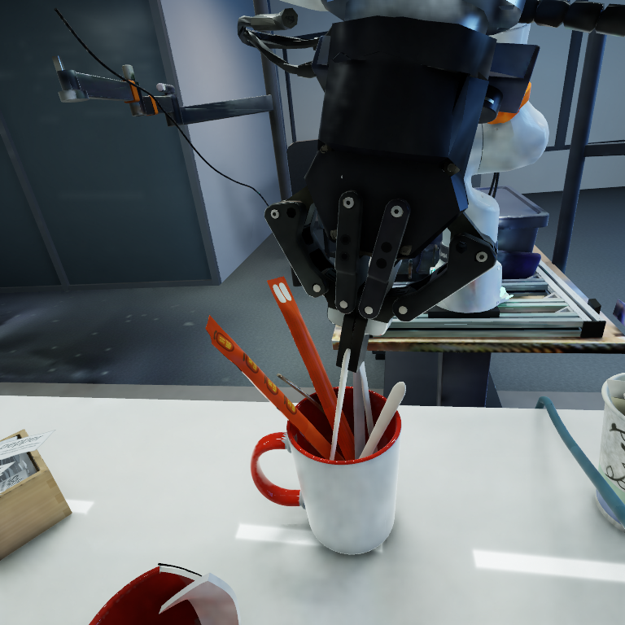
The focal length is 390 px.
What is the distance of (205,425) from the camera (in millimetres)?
486

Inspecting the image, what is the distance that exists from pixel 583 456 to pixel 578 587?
93 mm

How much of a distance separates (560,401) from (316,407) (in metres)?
1.764

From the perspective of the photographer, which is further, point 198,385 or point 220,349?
point 198,385

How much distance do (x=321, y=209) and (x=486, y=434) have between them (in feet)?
1.122

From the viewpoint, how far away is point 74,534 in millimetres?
365

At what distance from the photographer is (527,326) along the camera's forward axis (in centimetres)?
82.0

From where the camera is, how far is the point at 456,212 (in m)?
0.186

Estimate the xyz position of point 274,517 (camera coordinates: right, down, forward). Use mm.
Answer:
(-35, 190, 360)

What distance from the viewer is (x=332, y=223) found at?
0.212 meters

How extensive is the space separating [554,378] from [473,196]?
4.871 ft

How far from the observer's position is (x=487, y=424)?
43.9 centimetres

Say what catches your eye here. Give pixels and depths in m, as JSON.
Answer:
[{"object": "orange packet", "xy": [274, 285], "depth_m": 0.335}, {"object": "plastic knife", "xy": [341, 395], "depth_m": 0.249}, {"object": "blue cable", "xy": [587, 468], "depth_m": 0.284}]

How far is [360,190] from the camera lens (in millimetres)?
198

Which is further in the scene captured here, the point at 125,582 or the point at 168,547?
the point at 168,547

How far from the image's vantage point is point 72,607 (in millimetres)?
306

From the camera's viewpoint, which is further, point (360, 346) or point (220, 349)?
point (220, 349)

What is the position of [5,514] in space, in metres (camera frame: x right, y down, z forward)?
(-0.271, 0.179, 0.342)
